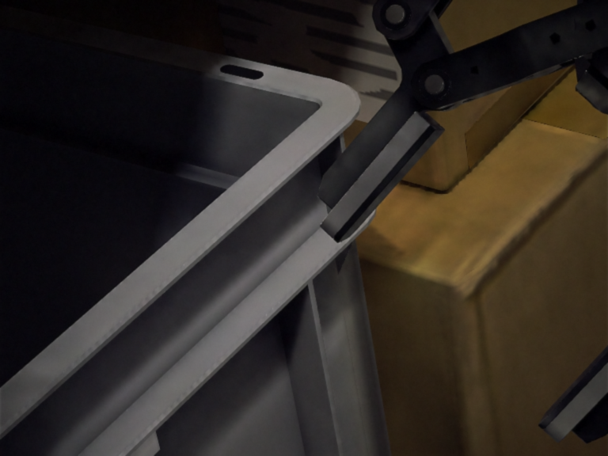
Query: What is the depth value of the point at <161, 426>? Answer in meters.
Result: 0.670 meters
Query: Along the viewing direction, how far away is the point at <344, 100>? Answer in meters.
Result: 0.698 meters
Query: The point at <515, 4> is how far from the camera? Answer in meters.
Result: 0.870 meters
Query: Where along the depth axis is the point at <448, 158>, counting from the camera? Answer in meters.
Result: 0.855 meters
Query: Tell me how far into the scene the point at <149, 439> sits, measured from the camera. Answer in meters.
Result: 0.637 meters
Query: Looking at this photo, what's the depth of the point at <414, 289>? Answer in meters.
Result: 0.827 meters
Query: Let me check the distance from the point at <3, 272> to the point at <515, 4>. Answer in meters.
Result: 0.244 meters
